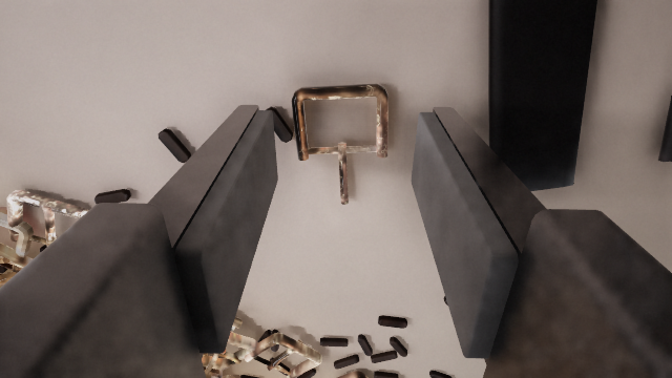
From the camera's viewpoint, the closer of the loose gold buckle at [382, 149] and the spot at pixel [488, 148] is the spot at pixel [488, 148].
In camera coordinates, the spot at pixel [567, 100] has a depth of 92 millimetres.
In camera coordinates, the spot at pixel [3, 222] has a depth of 116 millimetres.
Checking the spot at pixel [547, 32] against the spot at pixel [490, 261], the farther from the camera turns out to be the spot at pixel [547, 32].
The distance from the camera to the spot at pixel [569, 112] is 94 millimetres.
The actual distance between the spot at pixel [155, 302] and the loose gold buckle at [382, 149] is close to 72 millimetres.
